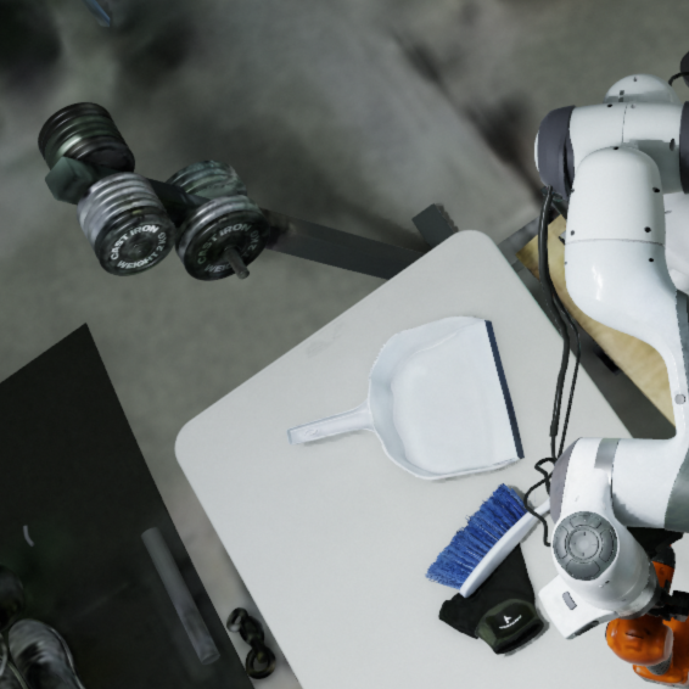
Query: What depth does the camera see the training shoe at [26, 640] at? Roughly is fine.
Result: 3.6m.
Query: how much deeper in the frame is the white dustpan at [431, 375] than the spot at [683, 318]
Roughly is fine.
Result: 0.8m.
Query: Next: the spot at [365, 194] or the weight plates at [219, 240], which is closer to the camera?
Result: The weight plates at [219, 240].
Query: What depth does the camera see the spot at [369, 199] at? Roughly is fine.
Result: 3.7m.
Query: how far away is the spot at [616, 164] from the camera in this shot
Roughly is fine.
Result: 1.8m.
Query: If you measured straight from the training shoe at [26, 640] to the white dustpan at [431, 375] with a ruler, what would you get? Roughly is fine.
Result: 1.4m.
